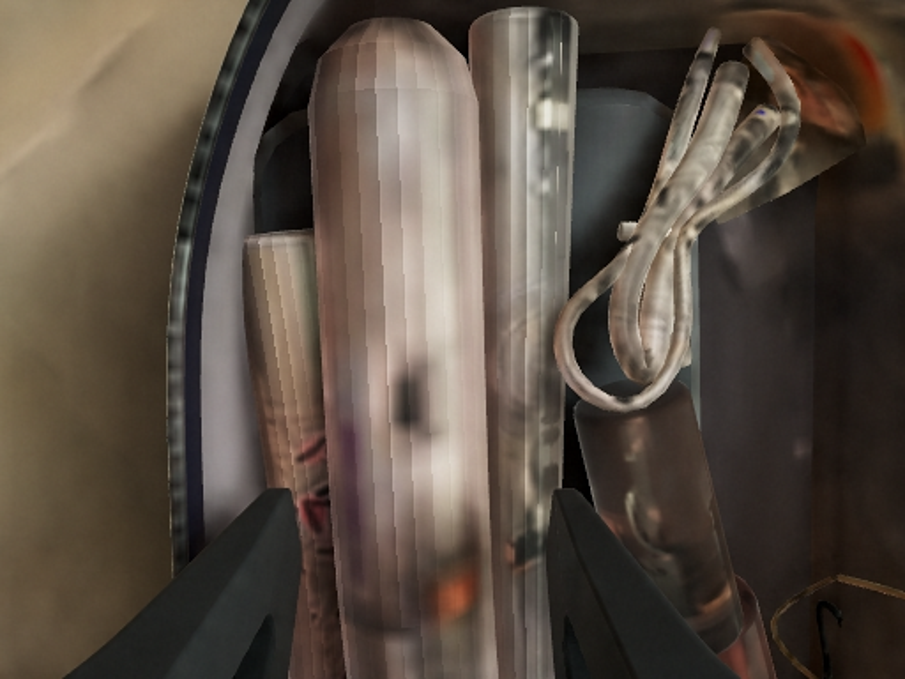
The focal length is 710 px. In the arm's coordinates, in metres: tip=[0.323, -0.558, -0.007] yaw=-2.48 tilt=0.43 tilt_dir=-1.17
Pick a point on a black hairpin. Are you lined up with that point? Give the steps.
Black hairpin: at (819, 612)
Going straight down, the gripper lands at: (412, 462)
Offset right in the picture ~ 0.083 m
Offset up in the picture ~ -0.041 m
Picture right, in the arm's axes = (cos(yaw), sin(yaw)) = (cos(-2.48), sin(-2.48)) = (-0.789, -0.614)
Picture up, in the arm's axes = (-sin(yaw), cos(yaw)) = (0.614, -0.789)
Move = offset right * picture right + offset up * picture up = 0.083 * (-0.789, -0.614) + (-0.041) * (0.614, -0.789) = (-0.091, -0.019) m
New position = tip + move = (0.323, -0.558) + (-0.091, -0.019) = (0.232, -0.577) m
Distance to move = sqrt((-0.091)**2 + (-0.019)**2) = 0.093 m
Lined up (within 0.02 m)? 0.093 >= 0.02, so no
